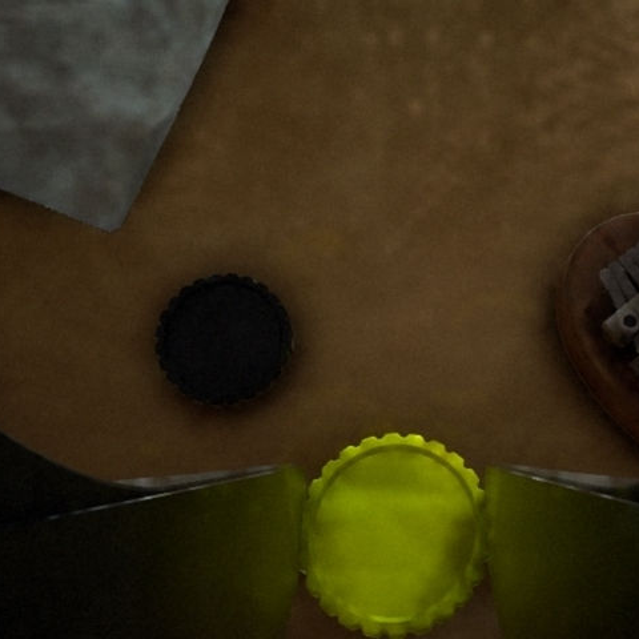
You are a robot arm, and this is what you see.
Operator: Are the gripper fingertips closer than 6 inches to the small black cap at x=245, y=341?
Robot: Yes
